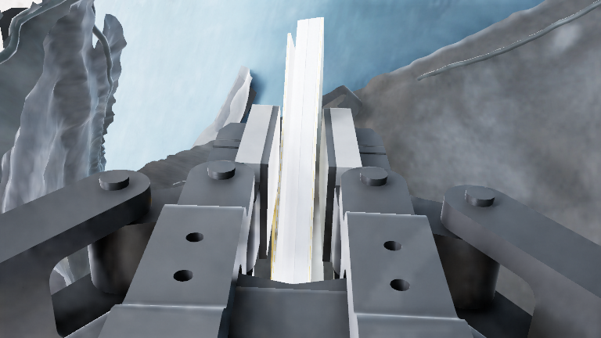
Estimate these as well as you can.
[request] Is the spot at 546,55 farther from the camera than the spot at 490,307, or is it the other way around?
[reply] It's the spot at 546,55.
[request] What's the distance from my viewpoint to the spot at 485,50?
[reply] About 0.212 meters from the camera.
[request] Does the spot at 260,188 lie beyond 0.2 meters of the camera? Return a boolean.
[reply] false
